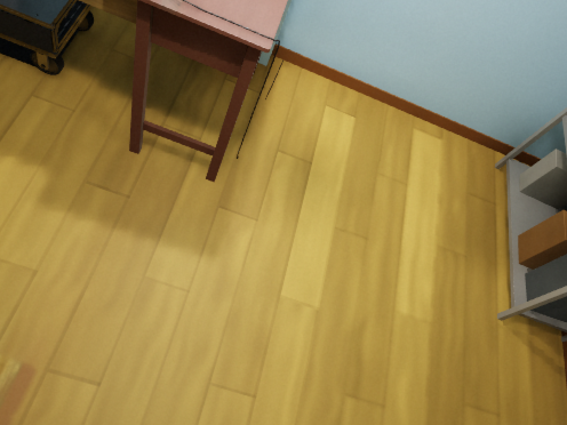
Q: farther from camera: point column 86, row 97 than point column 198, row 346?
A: yes
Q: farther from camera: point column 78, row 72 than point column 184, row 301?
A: yes
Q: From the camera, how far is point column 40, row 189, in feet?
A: 6.5ft
